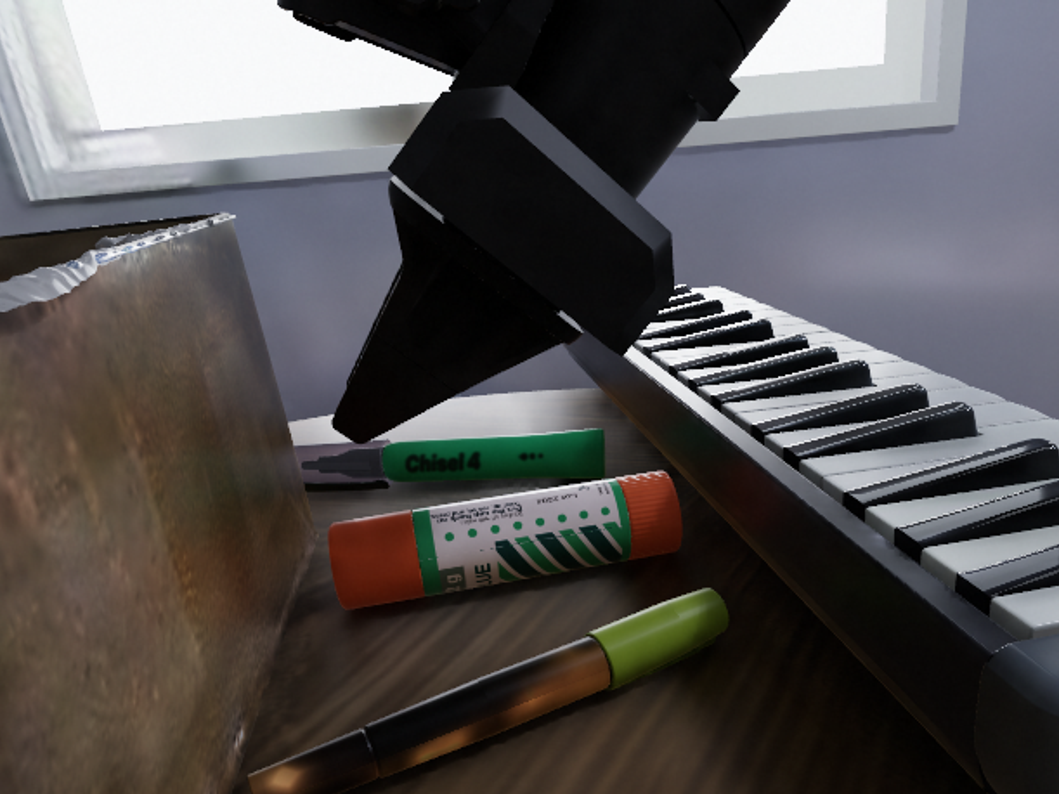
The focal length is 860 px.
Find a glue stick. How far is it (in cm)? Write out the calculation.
Position in the image: (451, 536)
Opposite edges: (418, 553), (679, 509)
Size in the image = √((679 − 418)² + (553 − 509)²) = 265 px
Real size ≈ 7.7 cm
Distance = focal length × real size ÷ size in the image = 860 × 7.7 ÷ 265 = 25.0 cm
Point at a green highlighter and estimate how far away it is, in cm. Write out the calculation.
Position in the image: (442, 456)
Opposite edges: (381, 457), (604, 453)
Size in the image = √((604 − 381)² + (457 − 453)²) = 223 px
Real size ≈ 8.6 cm
Distance = focal length × real size ÷ size in the image = 860 × 8.6 ÷ 223 = 33.2 cm
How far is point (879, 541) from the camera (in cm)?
18.3
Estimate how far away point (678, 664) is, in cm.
21.6
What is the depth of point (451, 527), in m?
0.245
